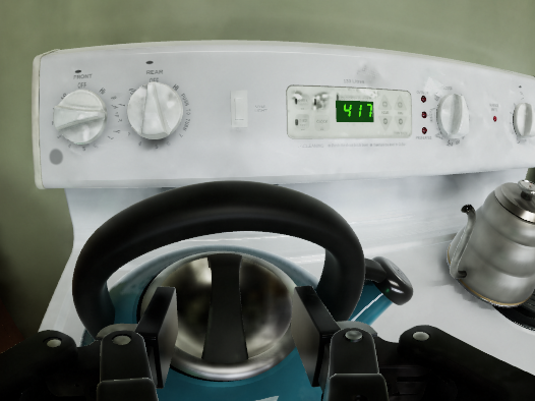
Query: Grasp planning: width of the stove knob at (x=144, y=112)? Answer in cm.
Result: 5
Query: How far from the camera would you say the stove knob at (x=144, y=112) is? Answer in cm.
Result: 27
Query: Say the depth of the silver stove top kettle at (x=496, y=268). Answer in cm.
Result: 25
